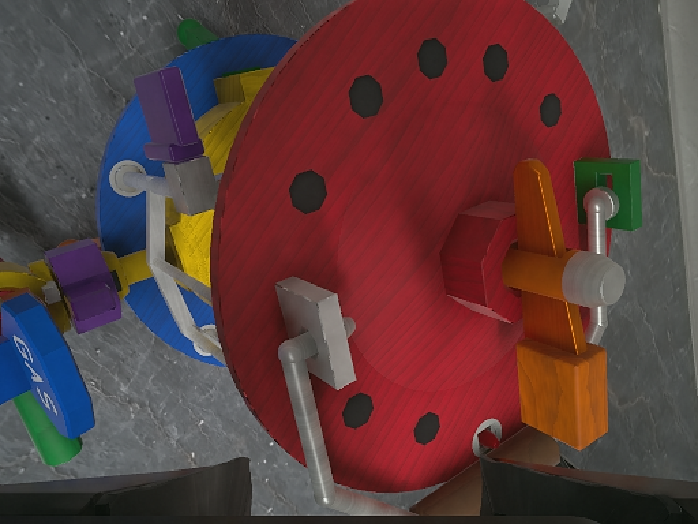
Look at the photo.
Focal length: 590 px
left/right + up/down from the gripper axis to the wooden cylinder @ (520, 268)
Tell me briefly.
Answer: Move 0.044 meters to the right and 0.045 meters up.
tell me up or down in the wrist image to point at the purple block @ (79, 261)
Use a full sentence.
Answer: To line up on the purple block @ (79, 261), the camera view shows the gripper should go up.
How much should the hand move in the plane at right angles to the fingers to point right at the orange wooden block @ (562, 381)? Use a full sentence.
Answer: Depth aside, aligning with the orange wooden block @ (562, 381) needs a move of 0.055 meters to the right and 0.014 meters up.
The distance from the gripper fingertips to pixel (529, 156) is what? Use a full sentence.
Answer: The gap from the gripper tips to pixel (529, 156) is around 0.125 meters.
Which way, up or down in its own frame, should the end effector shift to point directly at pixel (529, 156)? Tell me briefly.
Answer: It's up in the gripper's frame.
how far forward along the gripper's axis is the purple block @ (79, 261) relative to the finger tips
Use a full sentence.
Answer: The remaining forward travel before the fingers are even with the purple block @ (79, 261) is 0.104 meters.
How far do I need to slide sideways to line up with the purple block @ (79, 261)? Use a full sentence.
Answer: The horizontal offset in the image from the tool tip to the purple block @ (79, 261) is 0.106 meters to the left.
